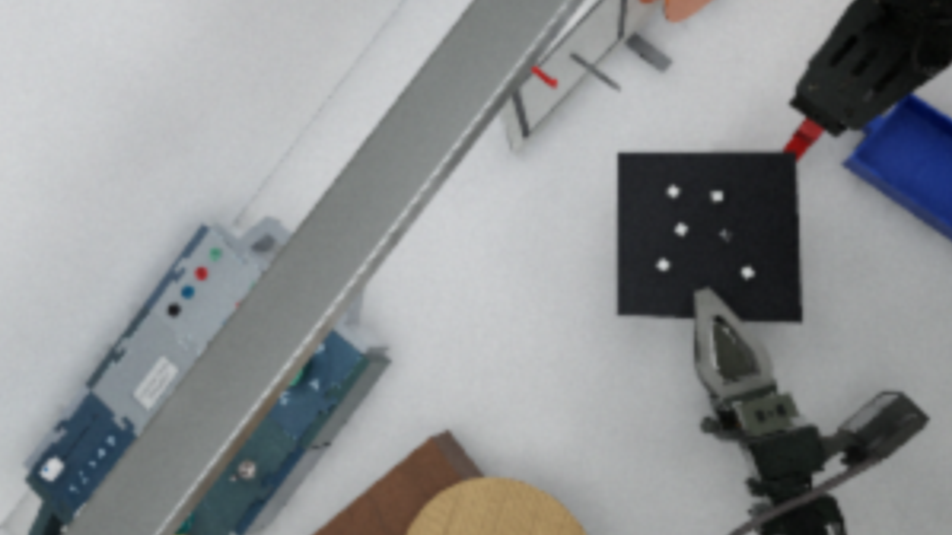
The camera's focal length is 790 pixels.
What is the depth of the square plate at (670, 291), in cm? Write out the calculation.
Physical span ≈ 11.4 cm
Opposite edges: (710, 152), (710, 289)
Span in pixels = 289 - 152 = 137 px
Distance = focal length · physical span / span in pixels = 790 · 11.4 / 137 = 65.7 cm
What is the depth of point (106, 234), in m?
0.71
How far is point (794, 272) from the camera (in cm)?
63.1
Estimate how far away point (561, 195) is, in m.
0.79
